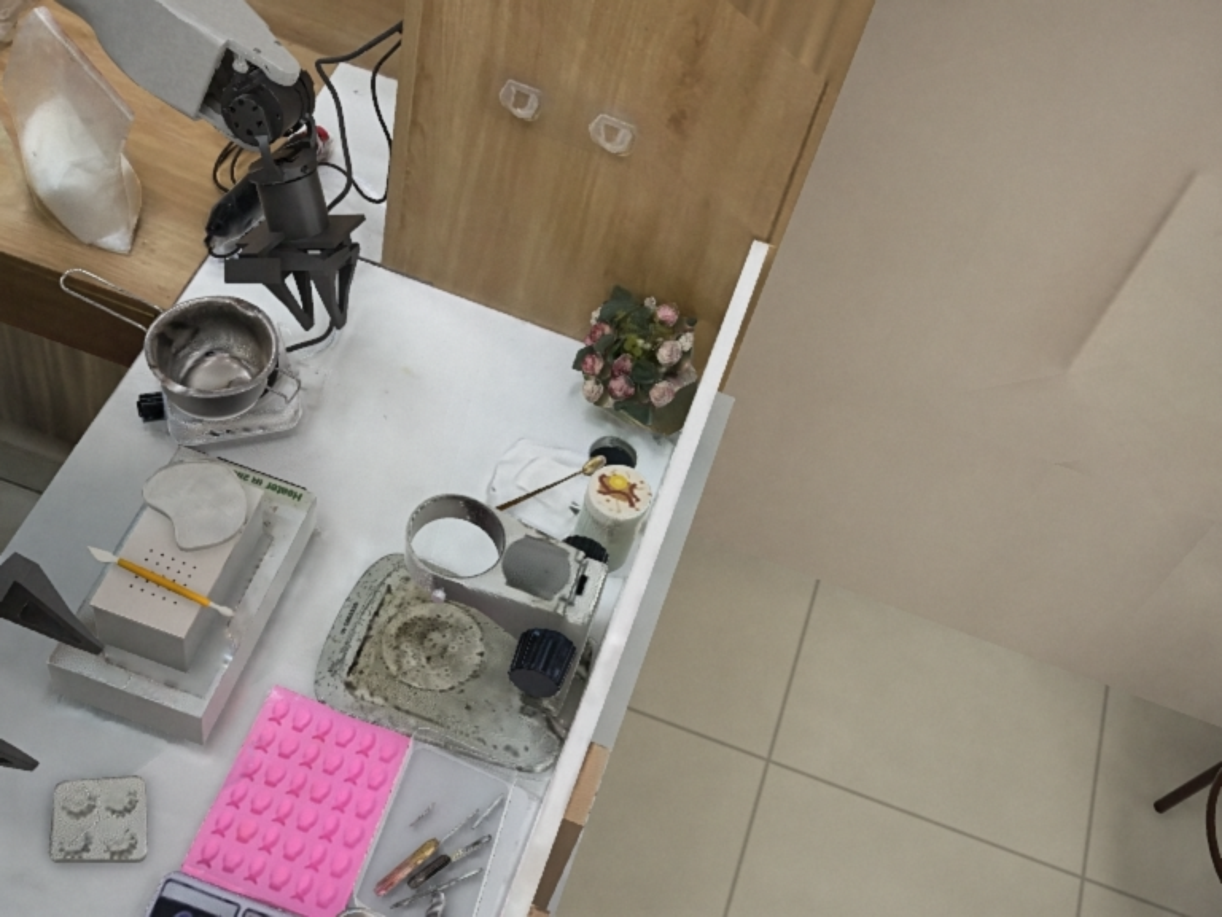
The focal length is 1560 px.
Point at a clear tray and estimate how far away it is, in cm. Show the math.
Location: (436, 780)
Edges: (381, 813), (493, 856)
Apparent size = √((493 - 381)² + (856 - 813)²) = 120 px
Actual size ≈ 10.7 cm
Distance = focal length × actual size / apparent size = 1560 × 10.7 / 120 = 139.1 cm
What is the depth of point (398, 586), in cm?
152.6
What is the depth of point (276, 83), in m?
1.347
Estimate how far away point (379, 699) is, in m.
1.450
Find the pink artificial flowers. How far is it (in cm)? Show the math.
Location: (635, 389)
Edges: (619, 419), (661, 305)
Apparent size = √((661 - 619)² + (419 - 305)²) = 121 px
Actual size ≈ 13.6 cm
Distance = focal length × actual size / apparent size = 1560 × 13.6 / 121 = 175.3 cm
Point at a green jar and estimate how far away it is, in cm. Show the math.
Location: (616, 503)
Edges: (582, 503), (639, 528)
Apparent size = √((639 - 582)² + (528 - 503)²) = 62 px
Actual size ≈ 6.2 cm
Distance = focal length × actual size / apparent size = 1560 × 6.2 / 62 = 156.0 cm
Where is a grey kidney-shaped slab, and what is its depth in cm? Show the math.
Location: (204, 521)
Edges: (170, 522), (235, 474)
Apparent size = √((235 - 170)² + (522 - 474)²) = 81 px
Actual size ≈ 7.3 cm
Distance = focal length × actual size / apparent size = 1560 × 7.3 / 81 = 140.6 cm
